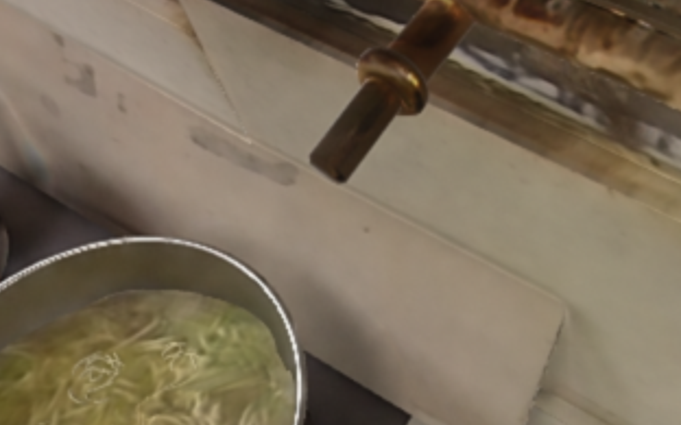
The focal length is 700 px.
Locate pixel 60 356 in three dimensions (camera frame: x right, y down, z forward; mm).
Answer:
(-218, 121, 659)

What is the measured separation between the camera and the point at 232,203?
2.224 feet

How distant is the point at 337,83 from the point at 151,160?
326mm

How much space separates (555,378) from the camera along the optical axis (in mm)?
607

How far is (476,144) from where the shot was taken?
0.394 metres

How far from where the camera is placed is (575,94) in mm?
342

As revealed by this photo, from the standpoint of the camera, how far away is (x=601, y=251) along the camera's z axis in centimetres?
39.2

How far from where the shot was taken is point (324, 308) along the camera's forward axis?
66.7 cm

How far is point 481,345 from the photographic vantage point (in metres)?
0.555

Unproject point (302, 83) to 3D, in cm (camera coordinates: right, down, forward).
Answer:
(-1.8, -8.2, 47.7)

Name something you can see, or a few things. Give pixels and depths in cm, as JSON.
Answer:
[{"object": "beige splash board", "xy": [175, 166], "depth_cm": 70.6}]

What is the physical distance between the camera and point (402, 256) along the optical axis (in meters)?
0.565
